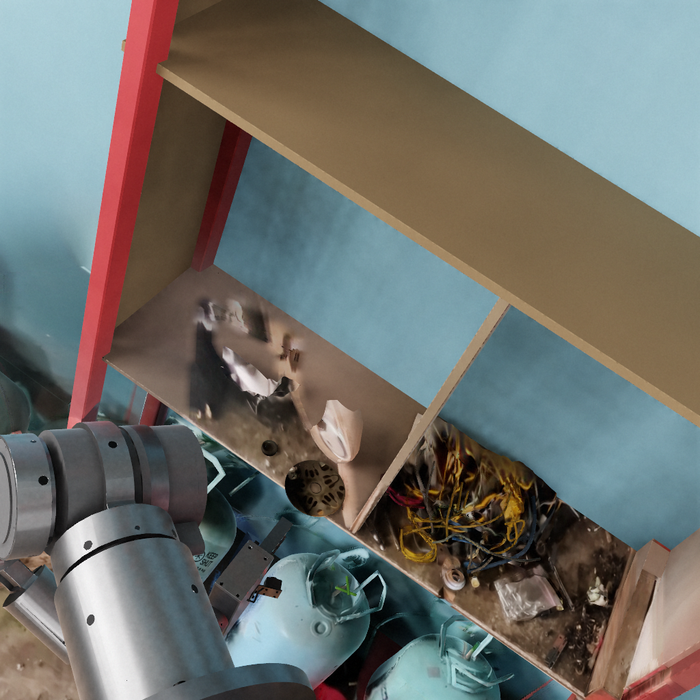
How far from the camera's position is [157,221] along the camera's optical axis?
4.614 ft

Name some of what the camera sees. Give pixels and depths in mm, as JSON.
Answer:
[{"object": "valve plate", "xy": [301, 489], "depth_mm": 1426}]

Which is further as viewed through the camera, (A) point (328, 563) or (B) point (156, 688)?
(A) point (328, 563)

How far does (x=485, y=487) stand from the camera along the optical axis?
150.9cm

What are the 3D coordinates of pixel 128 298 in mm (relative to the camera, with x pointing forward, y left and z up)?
(1489, 379, 88)

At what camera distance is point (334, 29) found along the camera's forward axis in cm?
121.0

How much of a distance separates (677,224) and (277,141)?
0.550 m

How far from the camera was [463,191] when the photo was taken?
1066 mm

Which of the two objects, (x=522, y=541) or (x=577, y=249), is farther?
(x=522, y=541)

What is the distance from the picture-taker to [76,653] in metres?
0.675

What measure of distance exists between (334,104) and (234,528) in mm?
1105

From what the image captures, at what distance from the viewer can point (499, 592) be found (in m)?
1.419

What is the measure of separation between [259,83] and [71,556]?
24.62 inches

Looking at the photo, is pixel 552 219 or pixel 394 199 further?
pixel 552 219

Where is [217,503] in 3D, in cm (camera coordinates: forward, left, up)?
(189.1, 28.9, -33.3)

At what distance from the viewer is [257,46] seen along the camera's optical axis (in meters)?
1.124

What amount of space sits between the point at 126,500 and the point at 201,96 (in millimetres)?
510

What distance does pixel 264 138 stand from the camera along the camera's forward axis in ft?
3.351
